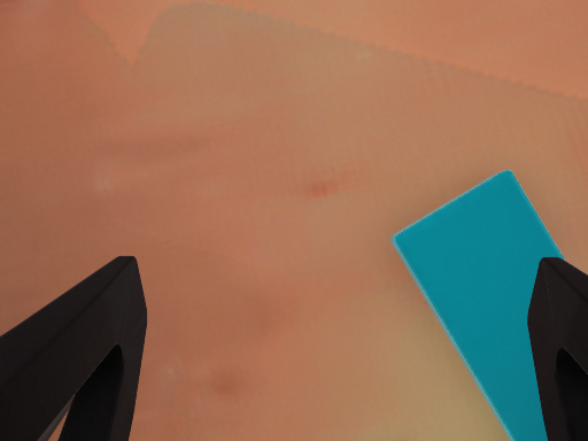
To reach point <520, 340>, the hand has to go right.
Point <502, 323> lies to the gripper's right.
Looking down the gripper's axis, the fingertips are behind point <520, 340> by 6.5 cm.
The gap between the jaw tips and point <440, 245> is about 10.4 cm.
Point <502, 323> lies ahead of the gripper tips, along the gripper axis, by 6.8 cm.
